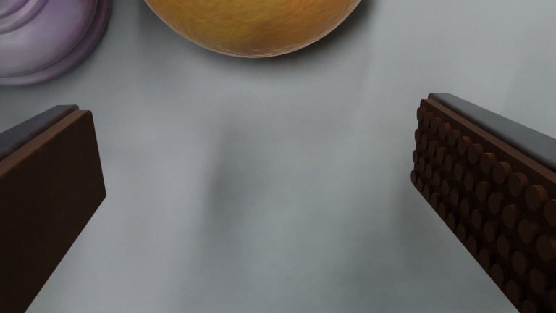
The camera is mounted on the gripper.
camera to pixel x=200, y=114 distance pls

About 184 mm

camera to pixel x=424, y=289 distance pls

About 178 mm

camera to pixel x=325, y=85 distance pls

About 188 mm

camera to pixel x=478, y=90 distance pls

About 190 mm

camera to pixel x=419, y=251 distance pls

About 180 mm

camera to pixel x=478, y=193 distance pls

About 69 mm

